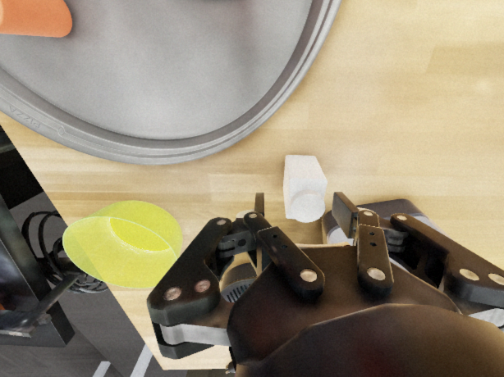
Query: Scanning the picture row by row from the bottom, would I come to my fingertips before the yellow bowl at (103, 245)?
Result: No
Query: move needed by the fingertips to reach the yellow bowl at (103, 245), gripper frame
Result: Left by 9.5 inches / down by 3.5 inches / forward by 2.7 inches
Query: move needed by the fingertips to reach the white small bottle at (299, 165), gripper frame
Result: Right by 0.2 inches / up by 1.0 inches / forward by 1.1 inches
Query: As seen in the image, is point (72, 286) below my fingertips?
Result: Yes
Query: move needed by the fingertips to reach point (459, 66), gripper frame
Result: Right by 5.9 inches / up by 4.5 inches / forward by 1.4 inches
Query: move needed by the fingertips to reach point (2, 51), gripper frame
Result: Left by 9.6 inches / up by 4.8 inches / forward by 1.8 inches
